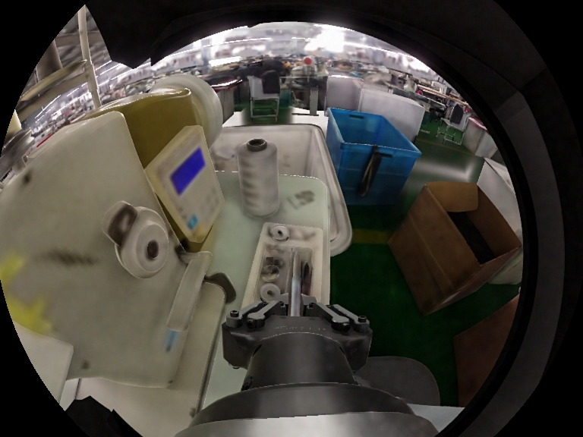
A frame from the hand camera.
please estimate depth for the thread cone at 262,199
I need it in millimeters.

293 mm, roughly.

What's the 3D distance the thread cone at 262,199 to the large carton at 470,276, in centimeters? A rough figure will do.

About 84 cm, straight-line.

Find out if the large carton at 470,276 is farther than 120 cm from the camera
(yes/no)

No.

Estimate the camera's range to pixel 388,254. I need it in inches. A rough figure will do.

Maybe 46 in.

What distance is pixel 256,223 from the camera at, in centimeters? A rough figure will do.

It's about 31 cm away.

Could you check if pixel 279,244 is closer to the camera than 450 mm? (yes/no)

Yes.

